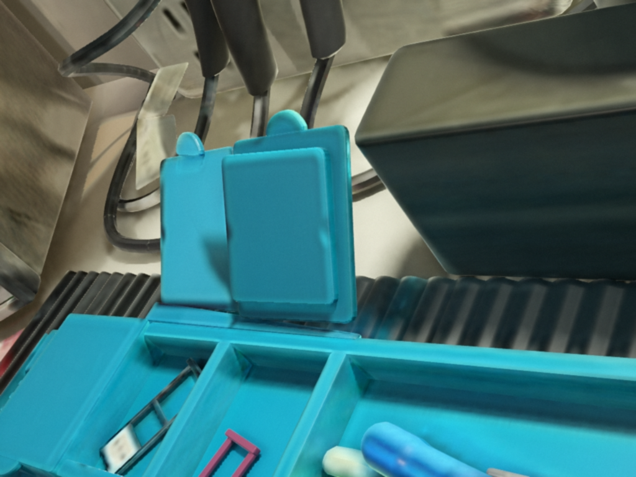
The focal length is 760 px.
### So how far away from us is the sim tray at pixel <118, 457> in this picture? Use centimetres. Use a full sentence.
The camera depth at the sim tray at pixel <118, 457> is 21.9 centimeters.

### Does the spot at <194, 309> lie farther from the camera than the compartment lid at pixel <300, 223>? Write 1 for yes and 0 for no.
1

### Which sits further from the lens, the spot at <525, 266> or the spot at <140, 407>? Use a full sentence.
Given the spot at <140, 407> and the spot at <525, 266>, the farther one from the lens is the spot at <140, 407>.

